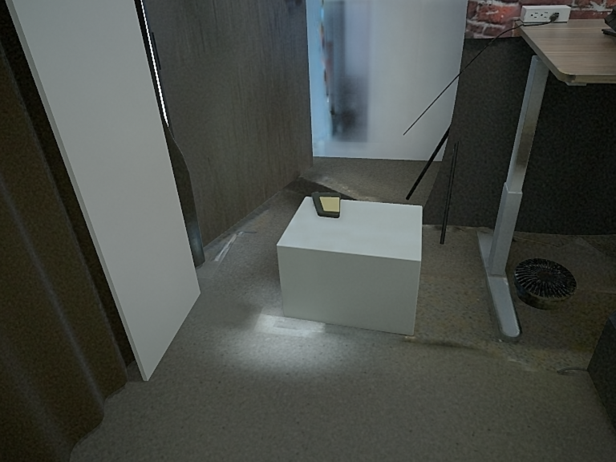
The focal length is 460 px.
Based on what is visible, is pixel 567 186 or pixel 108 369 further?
pixel 567 186

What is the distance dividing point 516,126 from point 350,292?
95.7 cm

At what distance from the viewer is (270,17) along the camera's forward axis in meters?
2.047

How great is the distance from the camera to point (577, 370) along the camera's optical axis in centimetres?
140.0

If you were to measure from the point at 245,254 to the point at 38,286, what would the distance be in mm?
1013

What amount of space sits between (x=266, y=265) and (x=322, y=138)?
1.137 metres

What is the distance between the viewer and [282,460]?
120.4 cm

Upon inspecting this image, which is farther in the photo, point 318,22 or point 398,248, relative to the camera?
point 318,22

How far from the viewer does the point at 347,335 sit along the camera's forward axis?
156.7cm

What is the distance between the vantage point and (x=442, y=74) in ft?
8.021

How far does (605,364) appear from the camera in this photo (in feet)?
4.106

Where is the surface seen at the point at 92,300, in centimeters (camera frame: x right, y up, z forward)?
(-57.9, -18.6, 123.4)

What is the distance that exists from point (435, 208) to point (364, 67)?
0.940 m

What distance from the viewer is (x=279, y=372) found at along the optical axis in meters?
1.448

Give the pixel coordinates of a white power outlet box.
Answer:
(545, 15)

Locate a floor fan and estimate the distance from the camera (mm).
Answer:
(545, 280), 1632 mm

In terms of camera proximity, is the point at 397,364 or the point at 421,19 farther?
the point at 421,19

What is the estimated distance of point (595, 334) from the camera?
1518 mm

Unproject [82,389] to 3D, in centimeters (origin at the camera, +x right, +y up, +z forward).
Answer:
(-59.9, -42.0, 121.8)
